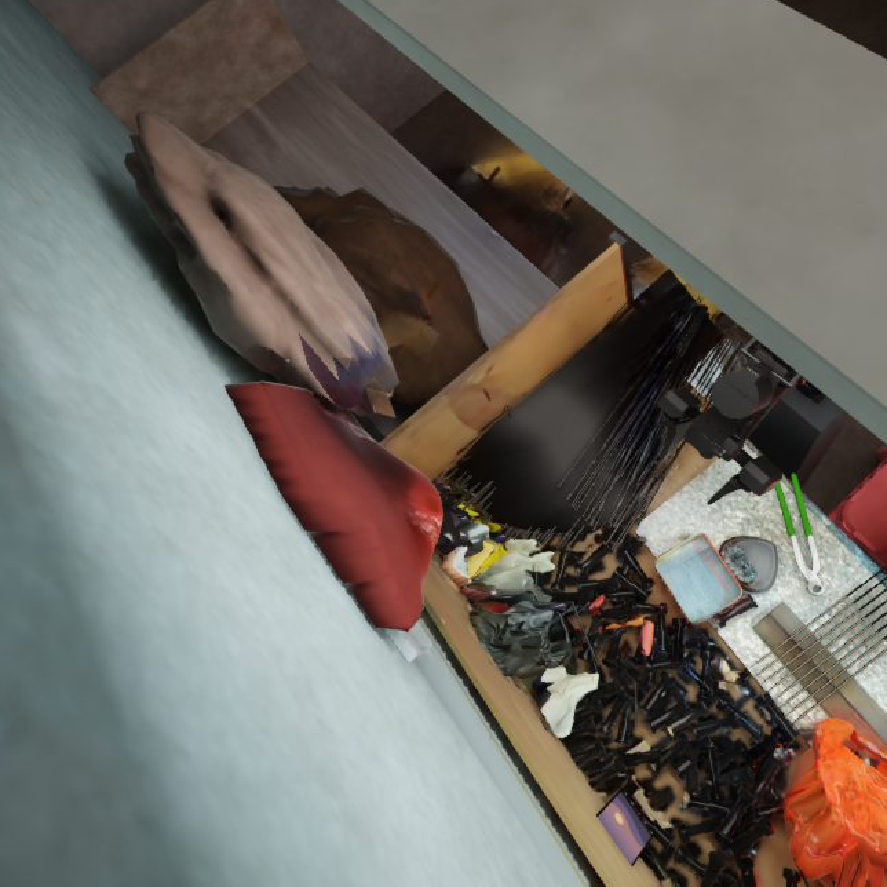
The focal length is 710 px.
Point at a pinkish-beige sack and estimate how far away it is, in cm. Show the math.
Pixel: (258, 254)
Edge pixels: (130, 134), (386, 415)
Apparent span = sqrt((386 - 130)**2 + (415 - 134)**2) = 380 px
Real span ~ 53.2 cm
Distance = focal length * real span / apparent span = 710 * 53.2 / 380 = 99.4 cm
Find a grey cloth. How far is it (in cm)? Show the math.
Pixel: (521, 650)
Edge pixels: (485, 650), (561, 617)
Apparent span = sqrt((561 - 485)**2 + (650 - 617)**2) = 83 px
Real span ~ 13.8 cm
Distance = focal length * real span / apparent span = 710 * 13.8 / 83 = 118.0 cm
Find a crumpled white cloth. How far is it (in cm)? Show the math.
Pixel: (550, 694)
Edge pixels: (535, 680), (577, 705)
Apparent span = sqrt((577 - 535)**2 + (705 - 680)**2) = 49 px
Real span ~ 7.7 cm
Distance = focal length * real span / apparent span = 710 * 7.7 / 49 = 111.6 cm
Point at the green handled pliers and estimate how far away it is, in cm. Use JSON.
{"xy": [809, 573], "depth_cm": 117.8}
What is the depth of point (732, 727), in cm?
110.6
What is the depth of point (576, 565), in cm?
127.5
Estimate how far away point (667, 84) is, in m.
0.407
